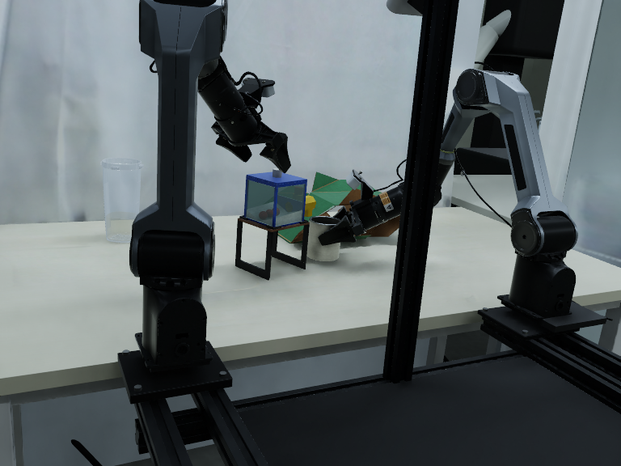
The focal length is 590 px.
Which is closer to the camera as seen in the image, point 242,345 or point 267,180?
point 242,345

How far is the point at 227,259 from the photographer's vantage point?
1.22 metres

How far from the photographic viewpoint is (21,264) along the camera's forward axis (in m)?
1.09

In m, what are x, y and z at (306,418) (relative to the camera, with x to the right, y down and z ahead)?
(-0.004, 0.229, 0.726)

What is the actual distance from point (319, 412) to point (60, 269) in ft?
2.00

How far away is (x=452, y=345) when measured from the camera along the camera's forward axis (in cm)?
262.0

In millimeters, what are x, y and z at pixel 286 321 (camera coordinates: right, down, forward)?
(-39, 143, 953)

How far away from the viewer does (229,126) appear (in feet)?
3.29

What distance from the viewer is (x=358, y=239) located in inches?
56.55

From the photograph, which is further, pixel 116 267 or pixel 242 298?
pixel 116 267

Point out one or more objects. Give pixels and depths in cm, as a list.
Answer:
- clear plastic pitcher (120, 196): 122.3 cm
- stand (240, 264): 116.7 cm
- lid (273, 177): 112.7 cm
- tank (289, 197): 111.5 cm

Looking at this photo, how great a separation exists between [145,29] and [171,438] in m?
0.45

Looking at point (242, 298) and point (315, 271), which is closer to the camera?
point (242, 298)

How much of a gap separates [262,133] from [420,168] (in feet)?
1.19

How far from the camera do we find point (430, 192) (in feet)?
2.49

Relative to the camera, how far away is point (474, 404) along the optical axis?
30.81 inches

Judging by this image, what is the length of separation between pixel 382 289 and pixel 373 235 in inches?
12.82

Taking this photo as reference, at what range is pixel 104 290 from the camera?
3.309 ft
